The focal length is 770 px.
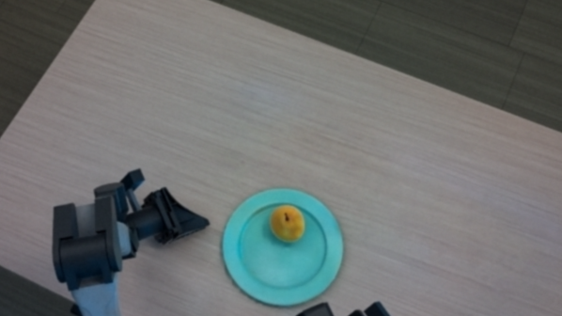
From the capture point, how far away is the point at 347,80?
1.730m

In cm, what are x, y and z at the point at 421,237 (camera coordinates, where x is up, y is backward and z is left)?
(-16.0, -157.0, -28.4)

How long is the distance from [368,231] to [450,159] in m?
0.241

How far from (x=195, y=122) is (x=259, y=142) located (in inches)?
5.95

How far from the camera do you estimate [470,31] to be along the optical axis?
2.585 m

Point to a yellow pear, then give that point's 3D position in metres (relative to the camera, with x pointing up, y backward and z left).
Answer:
(280, 218), at (-0.118, -1.504, 0.001)

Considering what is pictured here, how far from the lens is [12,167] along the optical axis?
5.424 feet

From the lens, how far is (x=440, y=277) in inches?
60.38

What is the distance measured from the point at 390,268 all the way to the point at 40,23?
1651 mm

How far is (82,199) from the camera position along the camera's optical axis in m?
1.619

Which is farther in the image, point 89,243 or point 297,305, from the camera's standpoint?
point 297,305

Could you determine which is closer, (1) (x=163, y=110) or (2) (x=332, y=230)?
(2) (x=332, y=230)

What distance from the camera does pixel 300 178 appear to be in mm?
1631

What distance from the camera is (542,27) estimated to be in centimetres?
258.6

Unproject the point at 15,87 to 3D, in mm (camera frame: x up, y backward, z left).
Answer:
(230, -2526, 872)

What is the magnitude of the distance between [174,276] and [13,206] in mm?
380

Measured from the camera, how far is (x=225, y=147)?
1.665 meters

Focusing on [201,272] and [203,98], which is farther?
[203,98]
